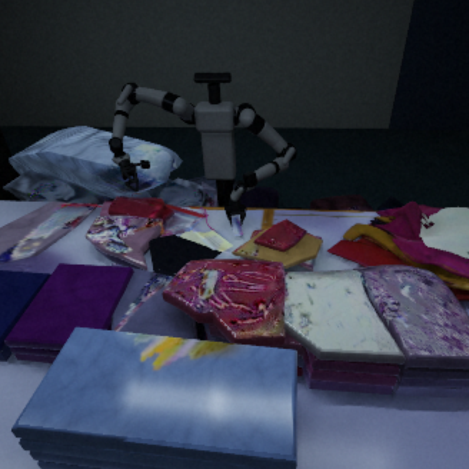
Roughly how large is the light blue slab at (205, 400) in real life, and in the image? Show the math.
True span: about 66.1 cm
Edge pixels: (40, 382), (297, 410)
Span in pixels = sqrt((297 - 40)^2 + (410 - 382)^2) = 259 px
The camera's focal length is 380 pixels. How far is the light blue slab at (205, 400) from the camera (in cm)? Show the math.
Distance from the camera = focal length * true span / span in pixels = 380 * 66.1 / 259 = 97.0 cm
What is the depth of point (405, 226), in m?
1.77
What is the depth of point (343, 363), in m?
1.13
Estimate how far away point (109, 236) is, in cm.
175.4
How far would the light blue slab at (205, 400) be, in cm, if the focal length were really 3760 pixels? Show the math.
Distance from the camera = focal length * true span / span in pixels = 3760 * 66.1 / 259 = 959.6 cm
